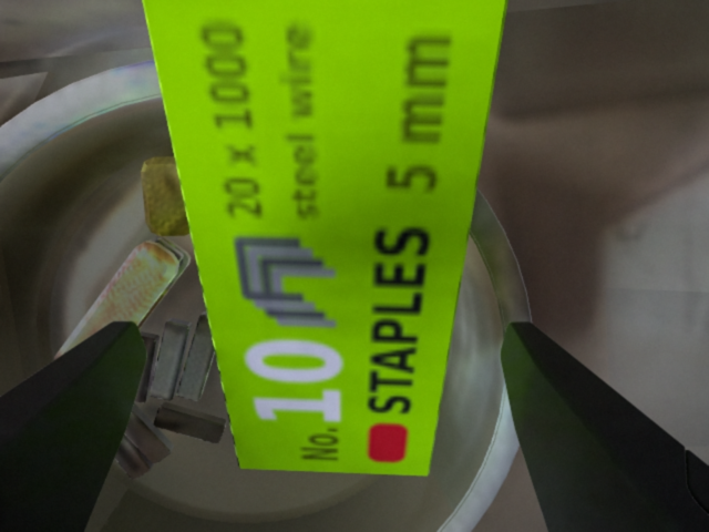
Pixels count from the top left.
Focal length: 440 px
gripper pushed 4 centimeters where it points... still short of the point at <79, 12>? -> Yes.
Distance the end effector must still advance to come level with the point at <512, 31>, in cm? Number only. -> 12.3
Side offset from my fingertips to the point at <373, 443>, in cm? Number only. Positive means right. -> 1.3
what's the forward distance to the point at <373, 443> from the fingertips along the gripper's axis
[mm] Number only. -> 18
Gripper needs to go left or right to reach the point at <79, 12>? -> left
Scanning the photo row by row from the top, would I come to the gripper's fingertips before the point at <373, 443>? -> Yes.
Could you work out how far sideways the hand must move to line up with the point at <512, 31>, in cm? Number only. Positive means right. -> 6.7
